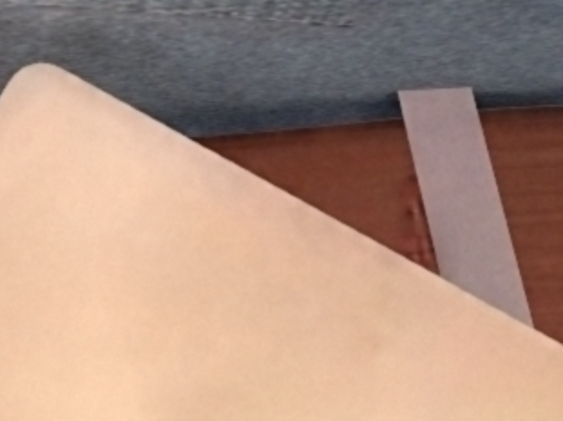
Pixel (534, 223) is how far from the camera?
a) 32 cm b) 8 cm c) 13 cm d) 20 cm
a)
Pixel (167, 114) is how far from the camera?
a) 66 cm b) 135 cm c) 32 cm
c)
Pixel (411, 185) is how far from the camera?
a) 56 cm b) 31 cm
b)
Pixel (509, 15) is how far from the camera?
a) 17 cm b) 8 cm c) 25 cm d) 12 cm
c)
Pixel (142, 35) is how far from the camera?
a) 6 cm b) 12 cm c) 23 cm
c)
